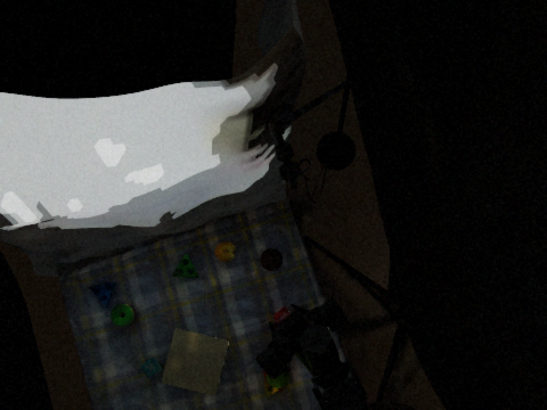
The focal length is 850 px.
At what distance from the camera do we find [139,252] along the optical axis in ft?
5.719

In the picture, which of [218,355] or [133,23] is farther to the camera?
[218,355]

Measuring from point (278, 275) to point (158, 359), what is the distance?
11.49 inches

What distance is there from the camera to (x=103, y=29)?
108.4 cm

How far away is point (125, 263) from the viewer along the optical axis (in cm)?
173.8

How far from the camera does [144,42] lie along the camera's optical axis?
1.174 m

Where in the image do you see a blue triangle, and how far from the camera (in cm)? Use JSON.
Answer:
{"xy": [108, 292], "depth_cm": 171.9}

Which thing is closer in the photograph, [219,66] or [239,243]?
[219,66]

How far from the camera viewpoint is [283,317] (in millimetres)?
1678

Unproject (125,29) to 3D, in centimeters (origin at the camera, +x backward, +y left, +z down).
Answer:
(-111.3, 19.3, -23.0)

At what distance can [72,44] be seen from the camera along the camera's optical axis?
1090 millimetres

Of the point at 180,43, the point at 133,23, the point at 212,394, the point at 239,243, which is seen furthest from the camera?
the point at 239,243

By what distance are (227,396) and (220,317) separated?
0.157 metres

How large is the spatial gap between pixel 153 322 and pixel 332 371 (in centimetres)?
41.2

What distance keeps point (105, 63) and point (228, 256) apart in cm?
64.1

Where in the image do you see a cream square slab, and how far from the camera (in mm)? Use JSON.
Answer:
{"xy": [203, 370], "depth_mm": 1641}

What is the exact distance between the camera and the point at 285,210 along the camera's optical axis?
1755 millimetres

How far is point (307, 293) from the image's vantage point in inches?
67.59

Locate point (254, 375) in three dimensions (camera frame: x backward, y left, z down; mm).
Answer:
(-1684, 37, 337)
